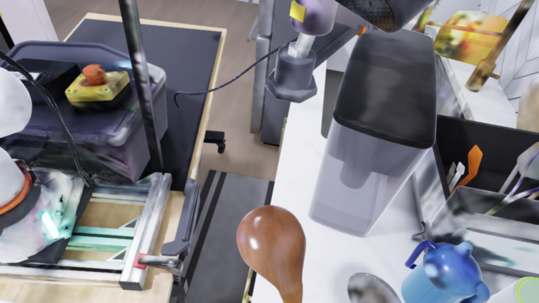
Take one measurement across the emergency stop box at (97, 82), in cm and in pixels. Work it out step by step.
True size ≈ 10.2 cm
Edges: (97, 64), (99, 110)
Size in the image = √((99 - 97)² + (110 - 64)²) = 46 px
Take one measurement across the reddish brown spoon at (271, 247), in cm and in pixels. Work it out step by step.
True size ≈ 8.4 cm
Edges: (271, 205), (271, 283)
Size in the image = 283 - 205 = 78 px
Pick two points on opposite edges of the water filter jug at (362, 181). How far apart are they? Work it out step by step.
True size ≈ 12.4 cm
Edges: (319, 168), (397, 193)
Size in the image = √((397 - 319)² + (193 - 168)²) = 82 px
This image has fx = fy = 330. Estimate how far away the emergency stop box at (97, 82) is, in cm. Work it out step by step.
Distance = focal length × true size / size in the image = 330 × 10.2 / 46 = 73.2 cm
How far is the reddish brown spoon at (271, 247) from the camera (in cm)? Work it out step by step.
Distance = focal length × true size / size in the image = 330 × 8.4 / 78 = 35.5 cm
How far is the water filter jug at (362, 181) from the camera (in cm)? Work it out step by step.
Distance = focal length × true size / size in the image = 330 × 12.4 / 82 = 49.9 cm
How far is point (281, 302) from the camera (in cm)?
51.0
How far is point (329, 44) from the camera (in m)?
0.311
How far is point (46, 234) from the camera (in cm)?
65.7
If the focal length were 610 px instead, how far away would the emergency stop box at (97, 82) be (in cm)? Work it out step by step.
Distance = focal length × true size / size in the image = 610 × 10.2 / 46 = 135.3 cm
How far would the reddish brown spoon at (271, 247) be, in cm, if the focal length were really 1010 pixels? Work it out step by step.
Distance = focal length × true size / size in the image = 1010 × 8.4 / 78 = 108.8 cm
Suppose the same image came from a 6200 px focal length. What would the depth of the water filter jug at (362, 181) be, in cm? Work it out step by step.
Distance = focal length × true size / size in the image = 6200 × 12.4 / 82 = 937.6 cm
